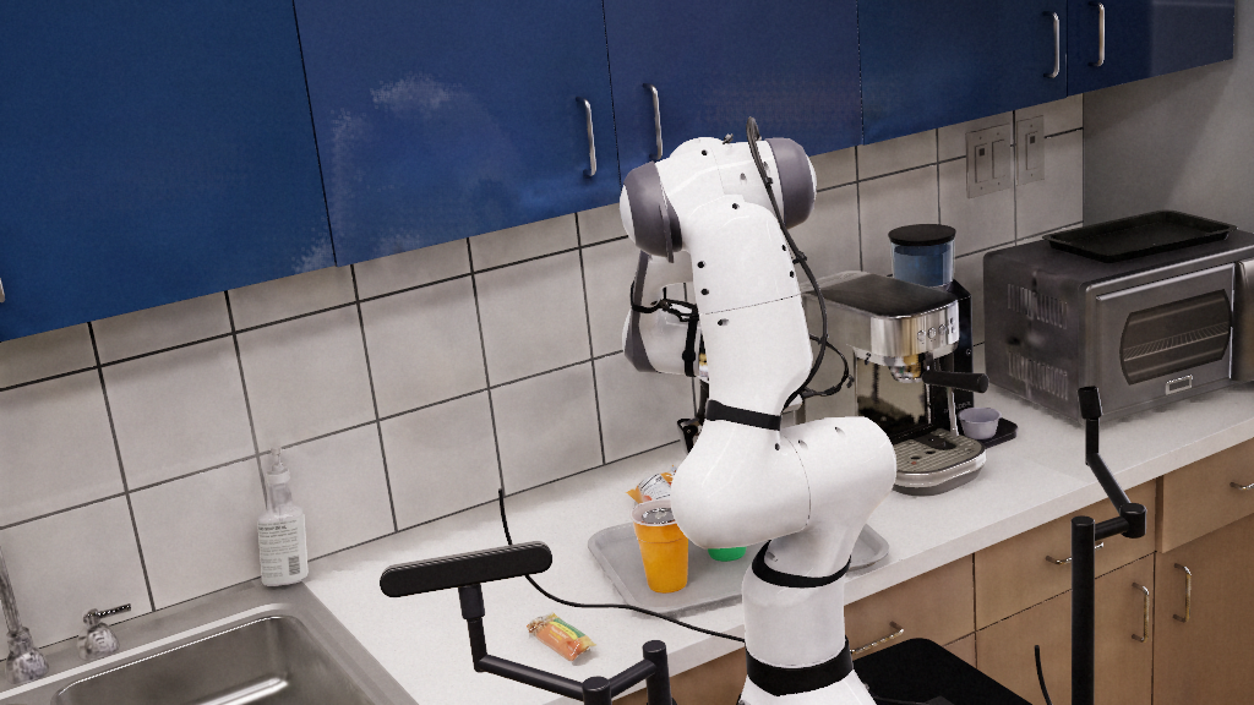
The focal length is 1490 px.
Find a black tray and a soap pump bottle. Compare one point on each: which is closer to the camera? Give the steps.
Black tray: at (1116, 234), depth ≈ 278.1 cm
Soap pump bottle: at (278, 520), depth ≈ 229.3 cm
Depths: 229.3 < 278.1
Answer: soap pump bottle
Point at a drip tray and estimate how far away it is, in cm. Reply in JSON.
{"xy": [908, 479], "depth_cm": 240.0}
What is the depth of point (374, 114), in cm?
190.2
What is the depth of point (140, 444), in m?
2.22
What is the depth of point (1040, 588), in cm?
244.3
